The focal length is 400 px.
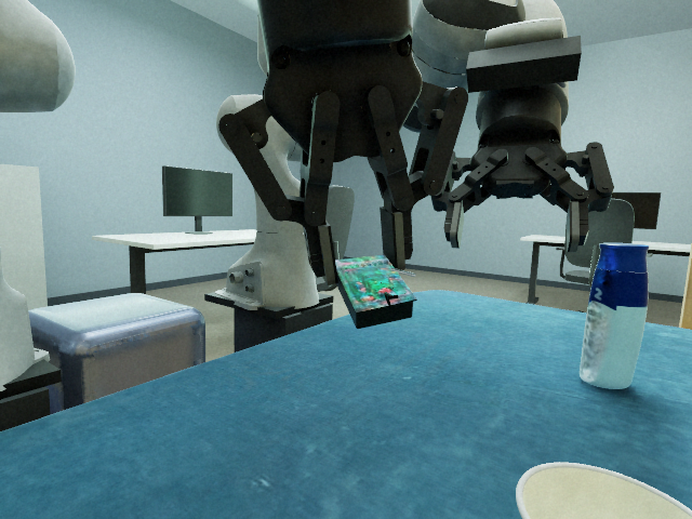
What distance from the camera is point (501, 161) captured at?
0.367 meters

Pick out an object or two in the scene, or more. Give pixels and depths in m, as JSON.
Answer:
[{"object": "green rectangular block", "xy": [378, 283], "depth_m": 0.225}]

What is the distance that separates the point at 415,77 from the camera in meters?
0.209

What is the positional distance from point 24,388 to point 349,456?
347 millimetres

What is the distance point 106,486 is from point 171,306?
0.392m

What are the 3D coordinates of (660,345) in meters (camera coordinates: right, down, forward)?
(0.496, 0.136, 0.633)

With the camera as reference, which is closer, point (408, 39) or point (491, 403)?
point (408, 39)

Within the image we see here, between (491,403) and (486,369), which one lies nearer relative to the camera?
(491,403)

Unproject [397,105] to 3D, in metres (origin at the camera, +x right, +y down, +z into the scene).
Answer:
(0.027, -0.081, 0.212)

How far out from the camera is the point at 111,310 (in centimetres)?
61.0

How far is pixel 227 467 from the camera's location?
30.5 cm

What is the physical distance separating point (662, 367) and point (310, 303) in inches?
21.61

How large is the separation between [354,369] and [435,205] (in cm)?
23.0

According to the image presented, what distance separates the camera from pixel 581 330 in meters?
0.701

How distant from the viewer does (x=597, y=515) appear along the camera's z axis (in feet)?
0.618

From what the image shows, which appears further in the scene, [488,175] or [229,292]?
[229,292]

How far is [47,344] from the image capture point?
0.524 m

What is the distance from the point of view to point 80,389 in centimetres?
50.6
